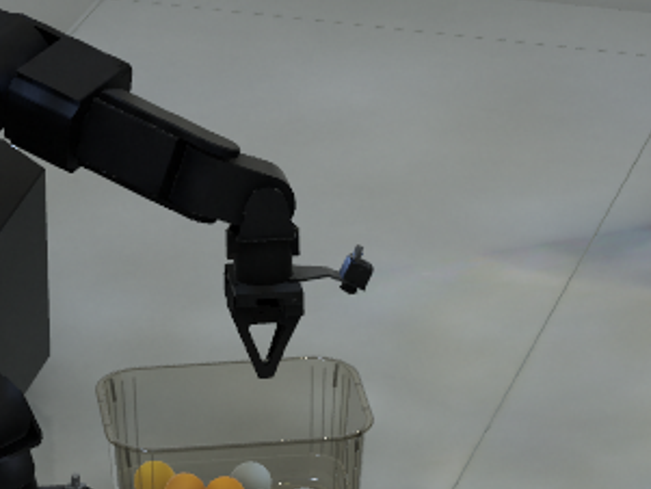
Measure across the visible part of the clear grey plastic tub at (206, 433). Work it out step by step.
Physical size ≈ 23.9 cm
Edge pixels: (110, 463), (362, 446)
Size in the image = √((362 - 110)² + (463 - 446)²) = 253 px
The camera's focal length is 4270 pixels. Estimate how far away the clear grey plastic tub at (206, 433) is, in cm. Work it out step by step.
Depth = focal length × physical size / size in the image = 4270 × 23.9 / 253 = 403.4 cm
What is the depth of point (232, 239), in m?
4.089
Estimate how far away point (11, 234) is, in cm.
418.3
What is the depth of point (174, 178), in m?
4.088
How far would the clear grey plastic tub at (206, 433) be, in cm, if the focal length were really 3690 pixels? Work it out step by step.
Depth = focal length × physical size / size in the image = 3690 × 23.9 / 253 = 348.6 cm
